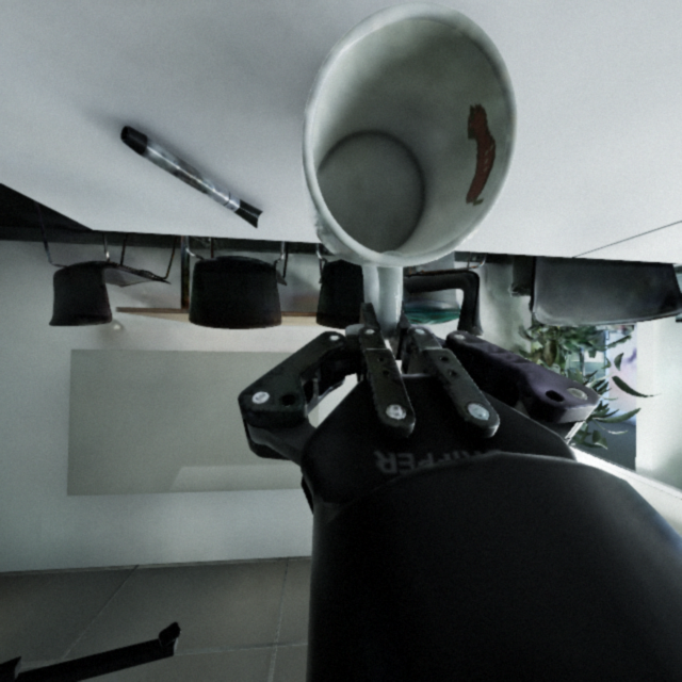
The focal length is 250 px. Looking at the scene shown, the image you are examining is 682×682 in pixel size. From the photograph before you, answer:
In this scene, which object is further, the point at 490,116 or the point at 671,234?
the point at 671,234

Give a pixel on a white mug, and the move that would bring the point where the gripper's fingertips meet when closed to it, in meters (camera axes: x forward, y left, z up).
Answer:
(421,146), offset (-0.005, -0.028, 0.113)

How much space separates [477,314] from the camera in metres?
1.41

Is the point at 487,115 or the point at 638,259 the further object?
the point at 638,259

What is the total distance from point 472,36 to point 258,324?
127.8 centimetres

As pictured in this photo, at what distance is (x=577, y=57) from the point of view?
0.440 ft

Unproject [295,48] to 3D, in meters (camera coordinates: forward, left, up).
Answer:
(0.133, 0.024, 0.155)

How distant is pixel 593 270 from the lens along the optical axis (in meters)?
0.77

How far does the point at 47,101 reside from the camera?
0.541ft

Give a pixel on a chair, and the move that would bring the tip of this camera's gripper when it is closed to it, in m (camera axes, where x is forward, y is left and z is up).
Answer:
(91,303), offset (1.189, 1.383, 0.188)

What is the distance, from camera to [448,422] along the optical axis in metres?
0.08

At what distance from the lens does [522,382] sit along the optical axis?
0.10 m

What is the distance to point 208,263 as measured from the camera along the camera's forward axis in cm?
128.2

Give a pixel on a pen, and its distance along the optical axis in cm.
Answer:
[150,152], 19.0 cm

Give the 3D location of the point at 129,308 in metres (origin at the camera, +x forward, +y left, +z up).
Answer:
(1.339, 1.131, 0.174)

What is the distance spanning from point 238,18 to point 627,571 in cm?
22.1

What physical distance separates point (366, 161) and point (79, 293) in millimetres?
1883

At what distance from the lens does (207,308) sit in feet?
4.12

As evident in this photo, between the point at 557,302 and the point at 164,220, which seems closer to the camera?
the point at 164,220

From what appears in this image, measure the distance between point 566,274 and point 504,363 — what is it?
3.010ft
